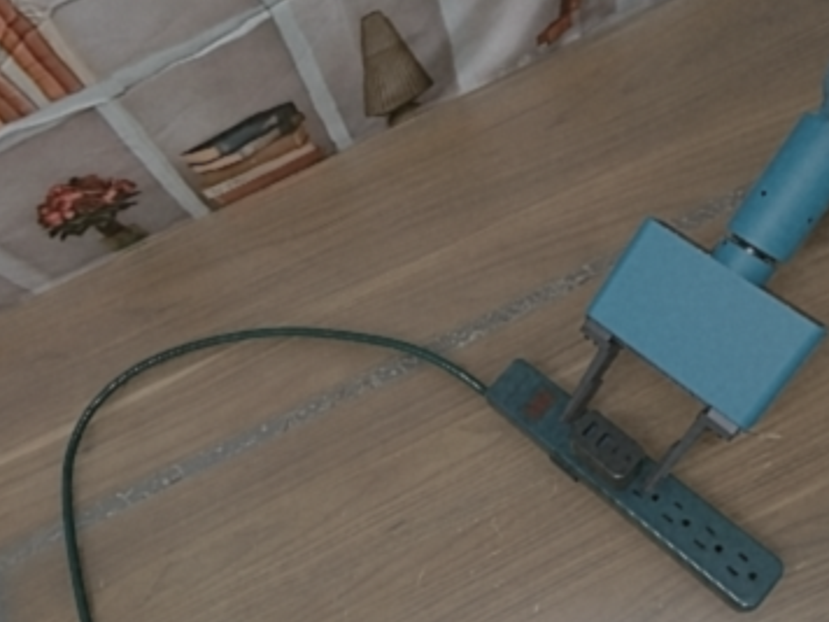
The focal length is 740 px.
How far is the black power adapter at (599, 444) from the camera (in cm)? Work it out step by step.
True size: about 5.9 cm
Edges: (575, 424), (637, 475)
Apparent size = sqrt((637 - 575)^2 + (475 - 424)^2) = 80 px
Distance from the camera = focal length * true size / apparent size = 740 * 5.9 / 80 = 54.6 cm
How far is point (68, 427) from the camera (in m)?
0.724
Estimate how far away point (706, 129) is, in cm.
73.3
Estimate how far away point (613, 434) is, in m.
0.545
